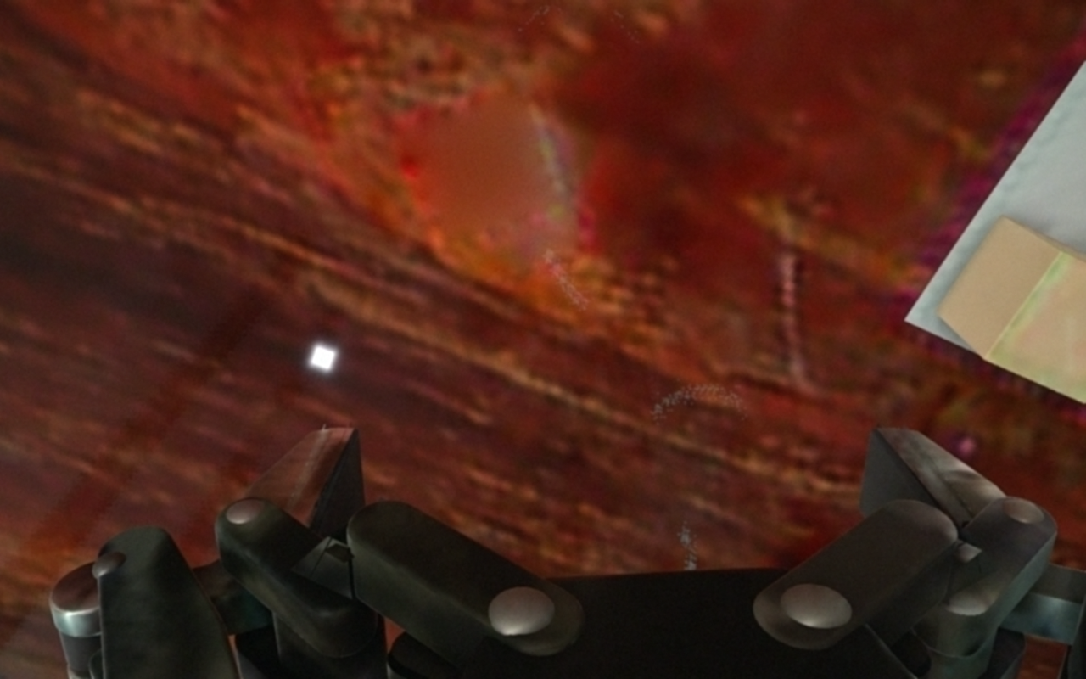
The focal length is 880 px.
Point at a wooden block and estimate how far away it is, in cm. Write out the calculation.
Position in the image: (1035, 307)
Edges: (1005, 368), (1063, 243)
Apparent size = sqrt((1063 - 1005)^2 + (368 - 243)^2) = 138 px
Actual size ≈ 3.2 cm
Distance = focal length * actual size / apparent size = 880 * 3.2 / 138 = 20.4 cm
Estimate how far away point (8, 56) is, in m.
0.21
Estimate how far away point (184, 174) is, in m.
0.22
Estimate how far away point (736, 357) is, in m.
0.24
